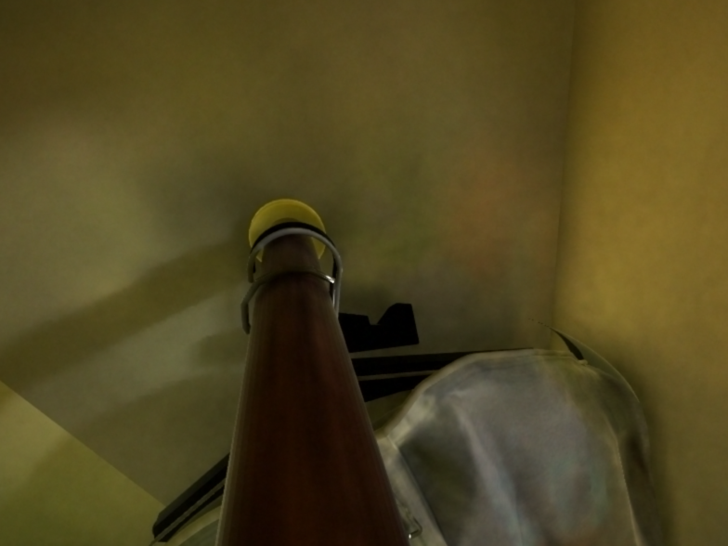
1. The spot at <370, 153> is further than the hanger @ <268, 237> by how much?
5.3 cm
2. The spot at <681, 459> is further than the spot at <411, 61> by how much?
3.4 cm
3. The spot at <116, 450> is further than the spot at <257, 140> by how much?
6.9 cm
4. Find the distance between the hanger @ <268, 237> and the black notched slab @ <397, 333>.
11.9 cm
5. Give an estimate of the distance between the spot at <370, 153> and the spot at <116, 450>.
34.1 cm
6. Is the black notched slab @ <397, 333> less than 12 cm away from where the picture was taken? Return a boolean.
false
